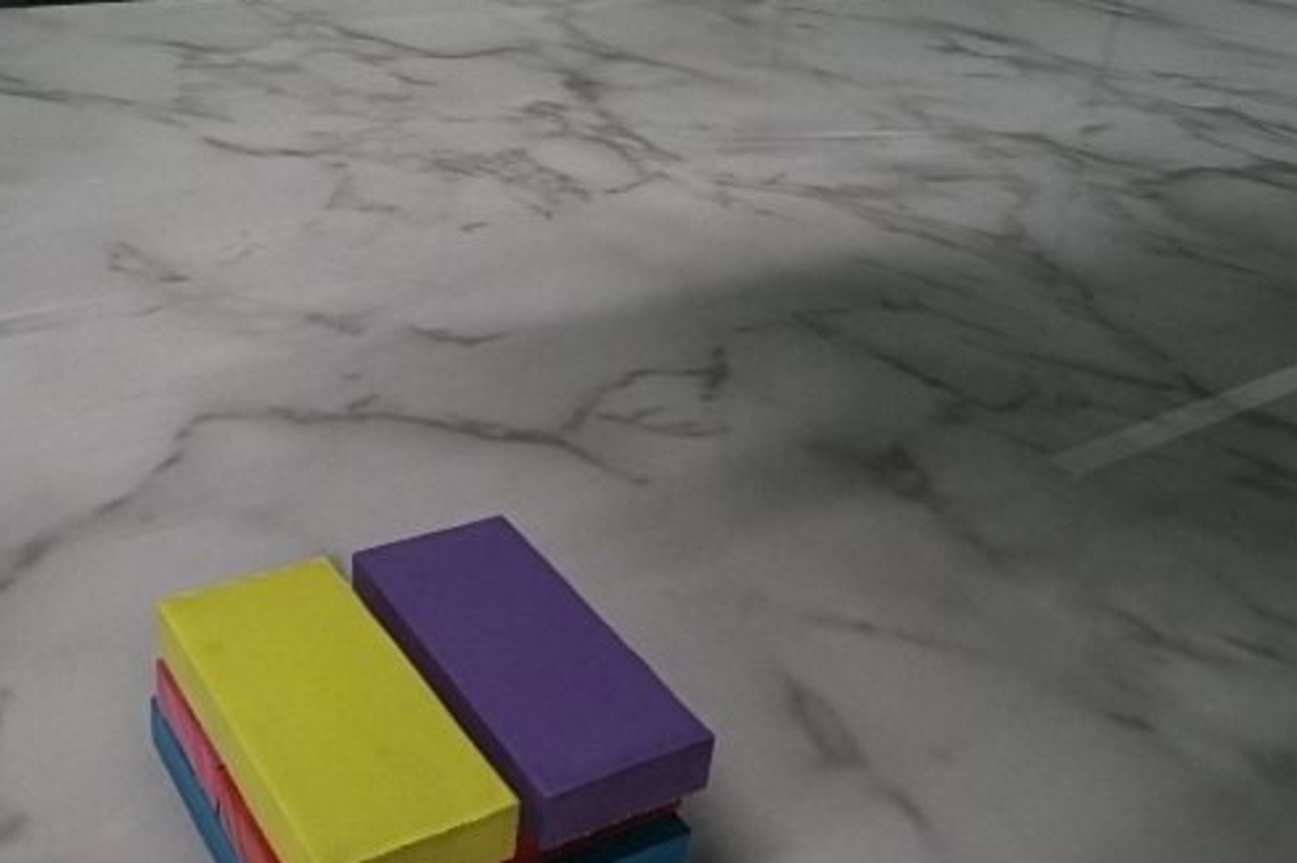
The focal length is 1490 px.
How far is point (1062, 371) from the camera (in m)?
0.271
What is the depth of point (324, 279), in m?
0.281
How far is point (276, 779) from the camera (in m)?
0.134
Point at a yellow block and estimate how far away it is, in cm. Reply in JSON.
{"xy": [363, 721], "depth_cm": 14.2}
